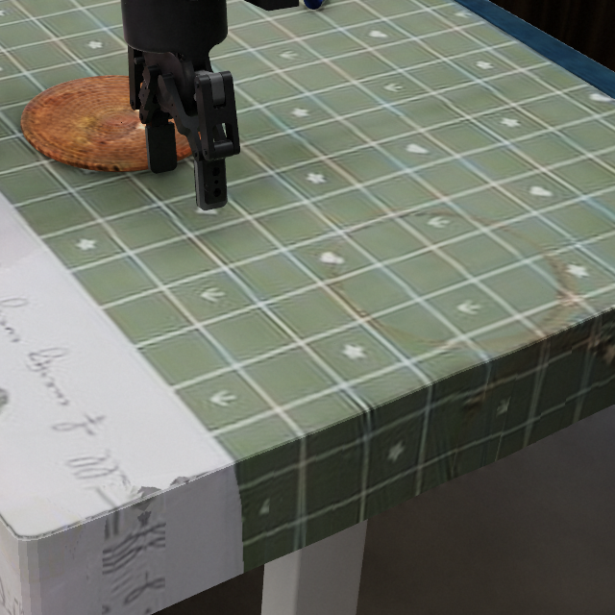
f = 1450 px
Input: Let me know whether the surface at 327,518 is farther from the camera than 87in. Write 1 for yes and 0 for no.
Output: 0
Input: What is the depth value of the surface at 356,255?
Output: It's 41.5in away.
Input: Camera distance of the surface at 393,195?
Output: Estimated at 44.3in.
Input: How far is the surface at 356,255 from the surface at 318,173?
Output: The distance is about 4.6in.
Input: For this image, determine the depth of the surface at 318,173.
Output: Somewhere near 45.1in.
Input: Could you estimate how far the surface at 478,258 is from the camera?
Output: Estimated at 41.8in.
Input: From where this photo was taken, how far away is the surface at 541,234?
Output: 43.0in.
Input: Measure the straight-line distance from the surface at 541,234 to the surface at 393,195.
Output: They're about 4.7in apart.
